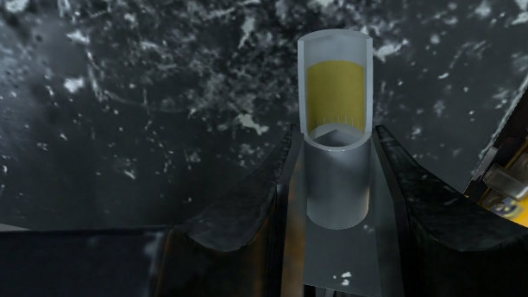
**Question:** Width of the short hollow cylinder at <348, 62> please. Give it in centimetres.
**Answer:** About 2.1 cm

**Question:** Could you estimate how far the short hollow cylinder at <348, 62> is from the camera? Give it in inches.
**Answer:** About 5.3 in

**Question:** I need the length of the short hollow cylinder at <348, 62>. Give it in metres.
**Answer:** About 0.061 m

